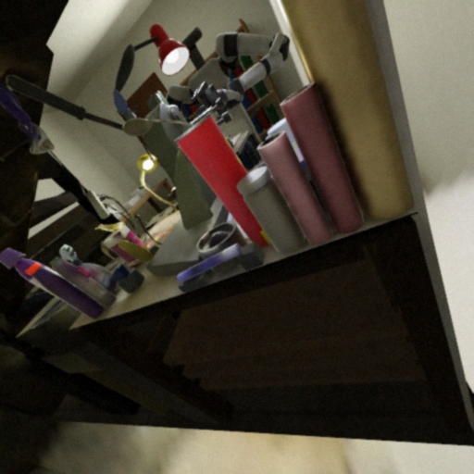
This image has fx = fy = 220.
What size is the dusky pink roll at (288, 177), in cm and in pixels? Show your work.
Actual size ≈ 17.2 cm
Edges: (269, 137), (320, 244)
Size in the image = sqrt((320 - 269)^2 + (244 - 137)^2) = 119 px
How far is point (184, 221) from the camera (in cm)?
66.3
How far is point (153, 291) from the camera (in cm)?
58.1
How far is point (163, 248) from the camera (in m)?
0.669
